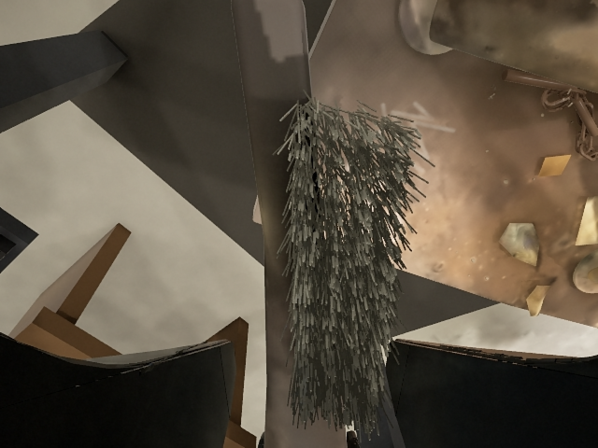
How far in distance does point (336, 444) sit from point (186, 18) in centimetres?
62.4

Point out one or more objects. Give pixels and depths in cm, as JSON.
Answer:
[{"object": "small golden-yellow square", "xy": [551, 167], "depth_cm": 24.6}, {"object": "rusty chain", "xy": [586, 128], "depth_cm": 23.1}, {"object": "small tan scrap", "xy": [534, 311], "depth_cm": 29.8}, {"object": "pointed grey yellow scrap", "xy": [521, 248], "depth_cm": 27.3}, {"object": "wire brush", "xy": [304, 374], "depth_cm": 9.4}]

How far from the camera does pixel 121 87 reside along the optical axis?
0.634m

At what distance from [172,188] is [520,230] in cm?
60.3

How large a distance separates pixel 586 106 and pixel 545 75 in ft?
0.301

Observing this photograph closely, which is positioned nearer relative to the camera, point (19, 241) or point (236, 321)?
point (19, 241)

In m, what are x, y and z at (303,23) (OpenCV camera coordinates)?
(0.001, -0.040, 0.079)

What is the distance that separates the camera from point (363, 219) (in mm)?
75

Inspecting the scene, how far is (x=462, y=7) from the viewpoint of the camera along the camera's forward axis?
180 millimetres

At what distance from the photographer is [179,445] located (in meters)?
0.062

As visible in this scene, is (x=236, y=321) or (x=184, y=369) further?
(x=236, y=321)

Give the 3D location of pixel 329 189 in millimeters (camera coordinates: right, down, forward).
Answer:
(6, -7, 73)

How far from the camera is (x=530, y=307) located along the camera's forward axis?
299 millimetres

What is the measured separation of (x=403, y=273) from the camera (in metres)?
0.856

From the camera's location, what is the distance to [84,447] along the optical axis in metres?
0.037

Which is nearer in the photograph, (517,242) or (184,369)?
(184,369)

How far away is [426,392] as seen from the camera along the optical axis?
0.078 meters

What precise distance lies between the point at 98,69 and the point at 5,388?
567 millimetres
